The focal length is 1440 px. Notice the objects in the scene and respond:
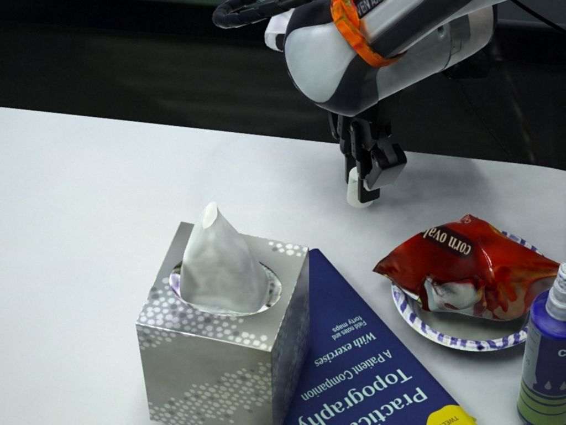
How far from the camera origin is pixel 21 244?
4.655 ft

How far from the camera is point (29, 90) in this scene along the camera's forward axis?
9.050ft

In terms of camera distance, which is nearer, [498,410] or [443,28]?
[443,28]

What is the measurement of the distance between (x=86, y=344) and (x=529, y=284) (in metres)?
0.407

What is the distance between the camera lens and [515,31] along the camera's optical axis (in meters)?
2.724

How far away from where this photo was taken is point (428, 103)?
270.2cm

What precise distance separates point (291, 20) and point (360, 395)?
1.064ft

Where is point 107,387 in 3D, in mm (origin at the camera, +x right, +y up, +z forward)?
(-158, -157, 1295)

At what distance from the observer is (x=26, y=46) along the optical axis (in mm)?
2851

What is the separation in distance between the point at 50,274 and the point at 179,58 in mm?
1465

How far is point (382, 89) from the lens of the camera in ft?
3.726

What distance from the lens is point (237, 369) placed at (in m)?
1.126

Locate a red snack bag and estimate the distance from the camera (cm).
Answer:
(456, 257), 128.2 cm

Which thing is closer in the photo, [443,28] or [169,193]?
[443,28]

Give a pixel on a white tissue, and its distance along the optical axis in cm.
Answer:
[211,263], 108.5 cm

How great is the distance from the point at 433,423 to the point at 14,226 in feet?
1.592

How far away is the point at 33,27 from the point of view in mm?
2891

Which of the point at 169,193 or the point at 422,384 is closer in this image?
the point at 422,384

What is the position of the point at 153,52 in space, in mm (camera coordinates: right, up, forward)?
(-253, 314, 2827)
